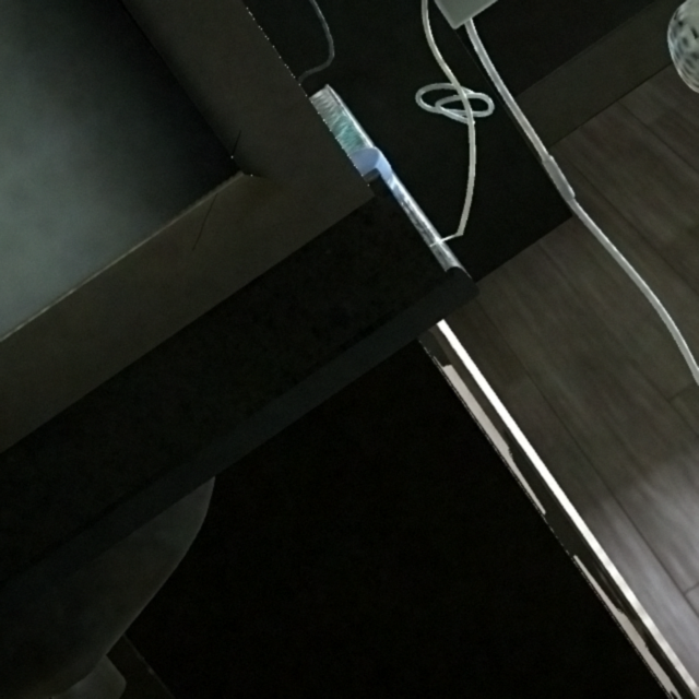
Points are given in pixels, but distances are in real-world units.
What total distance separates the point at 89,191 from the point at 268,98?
0.450 ft

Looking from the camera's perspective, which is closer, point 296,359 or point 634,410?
point 296,359

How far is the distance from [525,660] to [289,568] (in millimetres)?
254

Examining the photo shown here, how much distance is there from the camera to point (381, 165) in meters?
2.01

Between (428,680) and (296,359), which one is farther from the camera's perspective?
(428,680)

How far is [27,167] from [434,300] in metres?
0.30

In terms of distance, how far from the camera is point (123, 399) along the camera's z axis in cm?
188.0

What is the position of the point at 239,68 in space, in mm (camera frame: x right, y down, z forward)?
(-74, -189, 1815)

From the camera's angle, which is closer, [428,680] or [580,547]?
[580,547]

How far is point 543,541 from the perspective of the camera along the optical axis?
2554 mm

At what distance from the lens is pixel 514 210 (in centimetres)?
408.2

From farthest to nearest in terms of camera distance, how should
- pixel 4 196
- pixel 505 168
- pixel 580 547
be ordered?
pixel 505 168 → pixel 580 547 → pixel 4 196

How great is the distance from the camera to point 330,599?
2.54m

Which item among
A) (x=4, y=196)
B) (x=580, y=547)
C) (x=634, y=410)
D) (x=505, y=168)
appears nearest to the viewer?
(x=4, y=196)

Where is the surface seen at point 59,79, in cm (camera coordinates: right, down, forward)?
(-19.4, -18.1, 180.3)

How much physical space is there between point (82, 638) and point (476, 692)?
2.076 ft

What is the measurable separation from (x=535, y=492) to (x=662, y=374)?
1.57m

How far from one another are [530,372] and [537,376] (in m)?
0.03

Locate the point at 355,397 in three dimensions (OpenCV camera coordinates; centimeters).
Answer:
(0.6, 4.4, 247.5)

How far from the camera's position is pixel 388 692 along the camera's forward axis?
2.58m

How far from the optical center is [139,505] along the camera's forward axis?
191.2 cm

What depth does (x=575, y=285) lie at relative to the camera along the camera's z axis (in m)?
3.89

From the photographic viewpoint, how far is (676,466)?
3.28 meters
